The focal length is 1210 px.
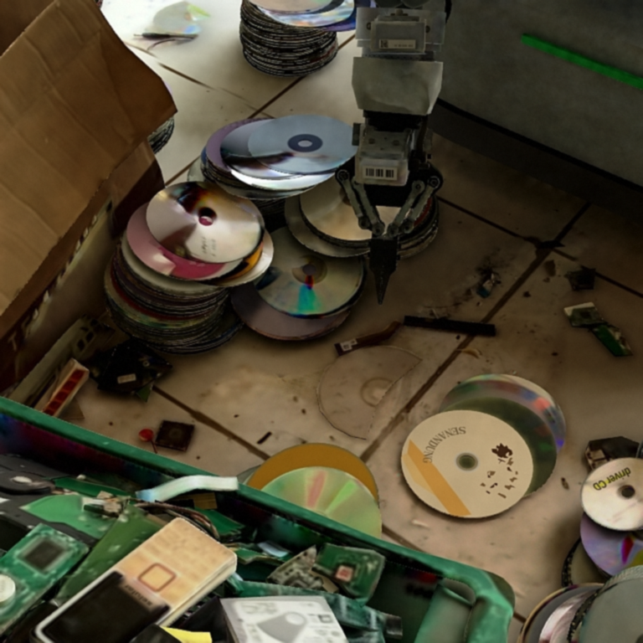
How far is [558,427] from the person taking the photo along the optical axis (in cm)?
114.0

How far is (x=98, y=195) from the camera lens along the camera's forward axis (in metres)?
1.177

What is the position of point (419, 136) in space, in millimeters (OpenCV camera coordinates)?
(79, -149, 974)

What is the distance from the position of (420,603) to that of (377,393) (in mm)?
432

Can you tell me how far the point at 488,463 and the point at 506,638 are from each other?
0.419 metres

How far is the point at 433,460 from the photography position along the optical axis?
111.2 centimetres

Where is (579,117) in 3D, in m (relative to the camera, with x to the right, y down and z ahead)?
(0.260, -0.205, 1.224)

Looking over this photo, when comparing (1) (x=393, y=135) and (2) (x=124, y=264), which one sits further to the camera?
(2) (x=124, y=264)

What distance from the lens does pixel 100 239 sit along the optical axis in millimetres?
1211

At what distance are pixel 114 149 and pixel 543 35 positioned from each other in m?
0.436

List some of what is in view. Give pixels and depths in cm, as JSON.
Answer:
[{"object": "beige printed disc", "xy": [450, 482], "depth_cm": 109.5}, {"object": "dark green disc", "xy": [499, 407], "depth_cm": 115.5}, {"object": "small green circuit board", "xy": [581, 319], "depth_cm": 123.0}]

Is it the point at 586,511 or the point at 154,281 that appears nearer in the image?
the point at 586,511

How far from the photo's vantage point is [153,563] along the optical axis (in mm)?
669

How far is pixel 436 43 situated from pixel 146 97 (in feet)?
0.892

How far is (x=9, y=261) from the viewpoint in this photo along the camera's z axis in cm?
101.0

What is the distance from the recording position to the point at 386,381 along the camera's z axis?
1179 mm

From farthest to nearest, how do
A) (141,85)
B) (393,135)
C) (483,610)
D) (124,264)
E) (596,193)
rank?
(596,193)
(124,264)
(141,85)
(393,135)
(483,610)

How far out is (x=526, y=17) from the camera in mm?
1198
